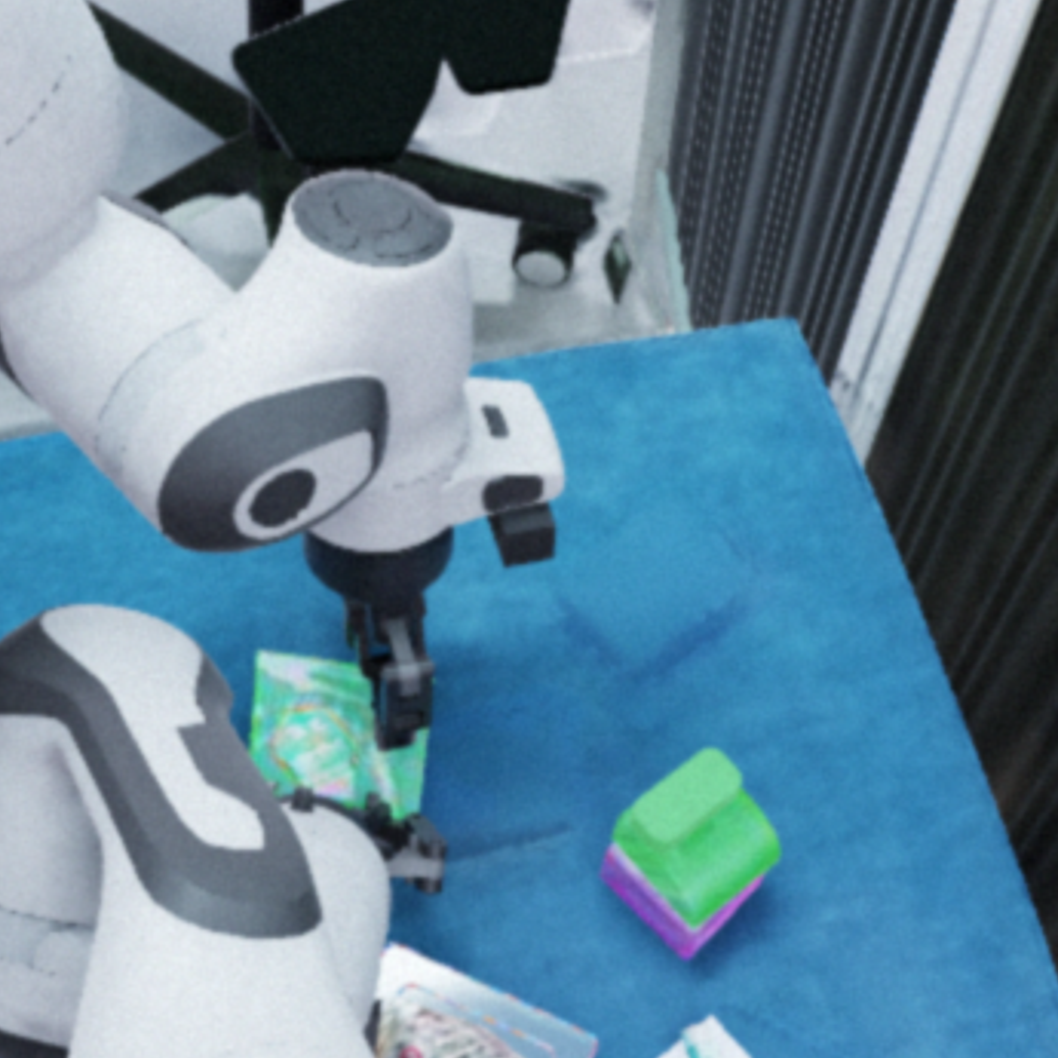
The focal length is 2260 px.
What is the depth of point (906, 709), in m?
1.281
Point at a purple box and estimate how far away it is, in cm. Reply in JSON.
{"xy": [663, 924], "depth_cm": 117.8}
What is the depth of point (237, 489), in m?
0.933
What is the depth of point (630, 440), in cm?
134.4
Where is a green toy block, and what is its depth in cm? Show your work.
Pixel: (703, 838)
Endpoints: (659, 785), (742, 889)
Size in the image = √((742 - 659)² + (889 - 785)²) = 133 px
Actual size ≈ 7.1 cm
Distance = focal length × actual size / size in the image = 2260 × 7.1 / 133 = 120.6 cm
